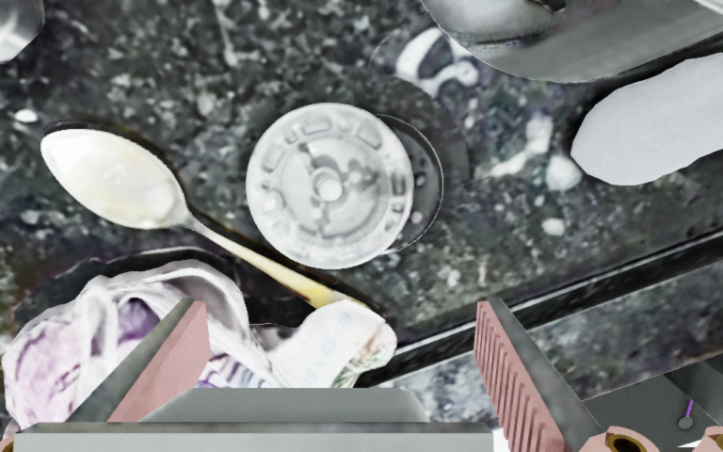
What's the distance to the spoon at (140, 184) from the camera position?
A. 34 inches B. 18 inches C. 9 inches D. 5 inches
C.
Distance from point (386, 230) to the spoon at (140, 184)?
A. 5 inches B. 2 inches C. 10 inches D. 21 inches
A.
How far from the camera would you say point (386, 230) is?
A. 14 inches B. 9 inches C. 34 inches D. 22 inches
B.
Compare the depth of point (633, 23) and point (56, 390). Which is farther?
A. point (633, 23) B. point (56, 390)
A.
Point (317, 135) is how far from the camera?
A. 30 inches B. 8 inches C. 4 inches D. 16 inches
B.
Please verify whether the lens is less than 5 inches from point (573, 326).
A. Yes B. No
B.
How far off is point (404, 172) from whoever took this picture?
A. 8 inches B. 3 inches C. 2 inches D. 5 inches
A.
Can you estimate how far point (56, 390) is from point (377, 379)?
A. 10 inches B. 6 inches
B.
